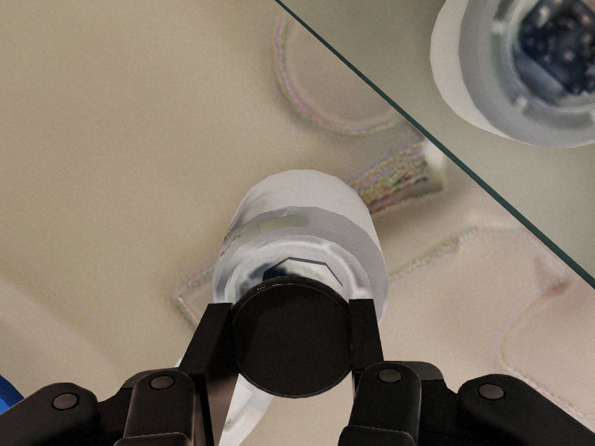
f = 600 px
camera to the round cover at <295, 320> distance pls
Report lengths in metres. Answer in JSON.
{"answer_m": 0.160}
How far from the camera would you say the point at <180, 128> is (metres)? Answer in JSON.
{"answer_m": 0.226}
dist the point at <570, 46> to the round cover at <295, 320> (metres)? Answer in JSON.
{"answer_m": 0.104}
whats closer to the camera the point at <570, 46> or the point at <209, 171>
Answer in JSON.
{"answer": "point at <570, 46>"}
Which lies at a shorter distance from the camera: the point at <227, 303> or the point at <104, 145>? Answer in JSON.
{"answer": "point at <227, 303>"}
Can you tell how far the point at <378, 321> is from the camera (metres)? Answer in JSON.
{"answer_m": 0.195}
How far into the scene is the point at <269, 78>, counting from the camera (metres)? Answer in JSON.
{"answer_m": 0.218}
